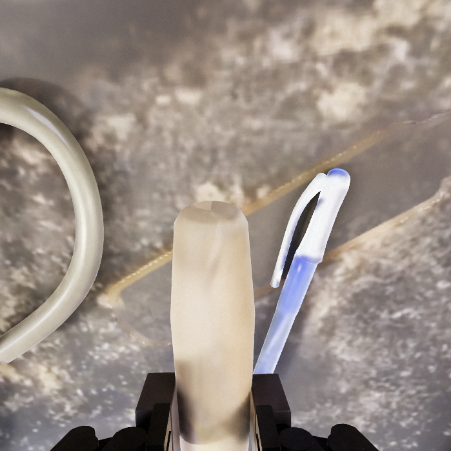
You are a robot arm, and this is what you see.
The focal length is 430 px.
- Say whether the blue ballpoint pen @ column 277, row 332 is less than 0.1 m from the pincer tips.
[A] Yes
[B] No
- [A] Yes
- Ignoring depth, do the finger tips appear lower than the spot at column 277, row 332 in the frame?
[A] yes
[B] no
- [A] yes
